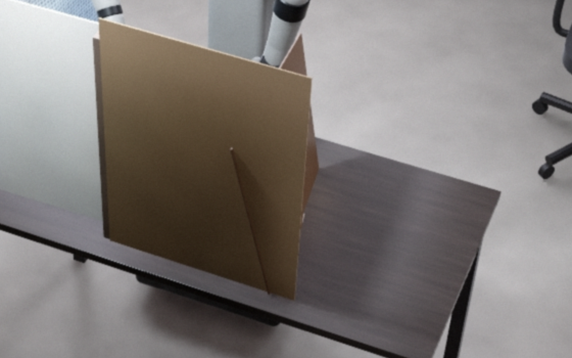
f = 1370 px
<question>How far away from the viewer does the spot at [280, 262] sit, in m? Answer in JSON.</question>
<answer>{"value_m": 3.26}</answer>
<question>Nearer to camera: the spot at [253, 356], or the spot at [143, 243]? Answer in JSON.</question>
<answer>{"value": "spot at [143, 243]"}</answer>
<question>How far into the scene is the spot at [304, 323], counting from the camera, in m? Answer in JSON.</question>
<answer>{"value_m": 3.27}</answer>
